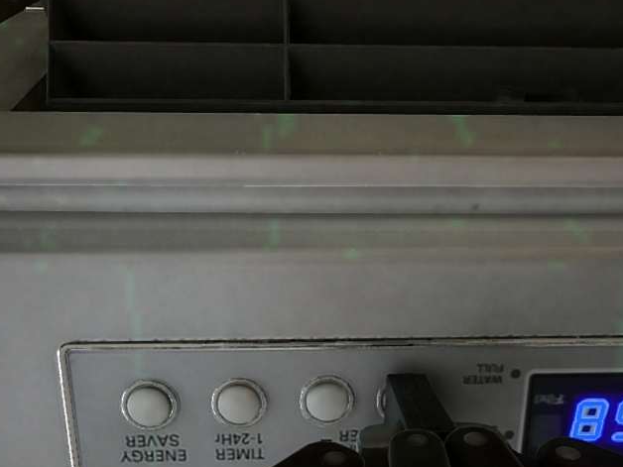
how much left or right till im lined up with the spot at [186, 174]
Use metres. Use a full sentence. For the fingers to line up with the spot at [186, 174], the hand should shift 0.061 metres left.
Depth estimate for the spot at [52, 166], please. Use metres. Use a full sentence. The distance between the lens and the spot at [52, 166] is 0.158 metres.
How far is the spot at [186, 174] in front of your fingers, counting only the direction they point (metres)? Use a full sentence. Depth-wise, along the approach, the spot at [186, 174] lies in front of the fingers by 0.011 metres.
